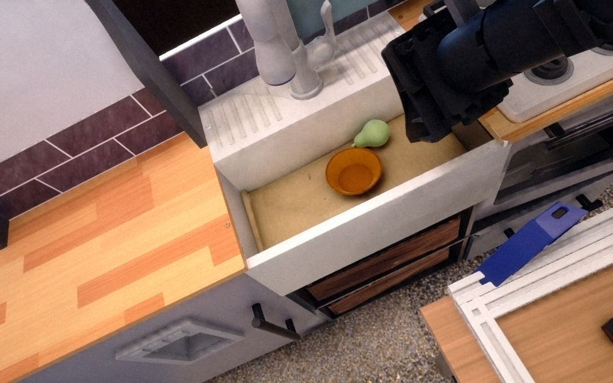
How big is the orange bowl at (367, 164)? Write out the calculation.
Physical size ≈ 8.1 cm
Edge pixels: (325, 171), (381, 171)
Size in pixels = 381 − 325 = 56 px
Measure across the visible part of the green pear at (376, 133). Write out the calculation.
Physical size ≈ 4.5 cm
Edge pixels: (359, 133), (389, 133)
Size in pixels = 389 − 359 = 30 px
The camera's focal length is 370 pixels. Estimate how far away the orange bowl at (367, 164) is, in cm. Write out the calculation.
Distance from the camera = focal length × physical size / size in pixels = 370 × 8.1 / 56 = 53.5 cm
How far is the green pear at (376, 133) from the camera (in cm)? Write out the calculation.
Distance from the camera = focal length × physical size / size in pixels = 370 × 4.5 / 30 = 55.5 cm
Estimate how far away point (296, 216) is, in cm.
54.0
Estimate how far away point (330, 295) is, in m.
0.715
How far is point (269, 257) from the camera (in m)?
0.430
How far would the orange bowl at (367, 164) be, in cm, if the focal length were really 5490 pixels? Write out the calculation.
Distance from the camera = focal length × physical size / size in pixels = 5490 × 8.1 / 56 = 794.1 cm
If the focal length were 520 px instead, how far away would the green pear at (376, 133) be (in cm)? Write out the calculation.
Distance from the camera = focal length × physical size / size in pixels = 520 × 4.5 / 30 = 78.0 cm
